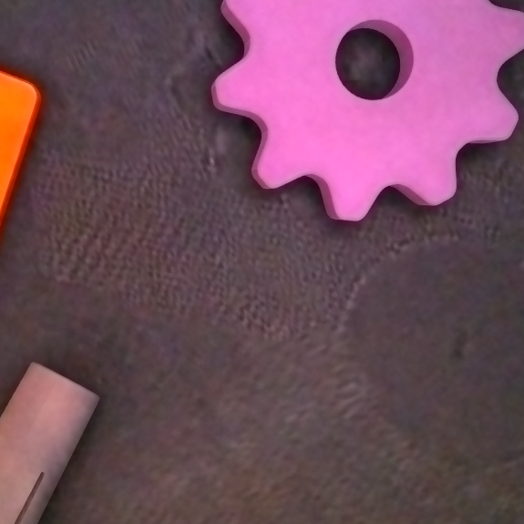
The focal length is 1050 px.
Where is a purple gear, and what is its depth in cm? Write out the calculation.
Pixel: (294, 119)
Endpoints: (242, 40), (498, 70)
Apparent span = √((498 − 242)² + (70 − 40)²) = 258 px
Real span ≈ 4.3 cm
Distance = focal length × real span / apparent span = 1050 × 4.3 / 258 = 17.5 cm
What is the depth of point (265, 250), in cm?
19.1
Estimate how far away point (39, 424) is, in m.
0.18
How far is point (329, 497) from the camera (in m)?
0.20
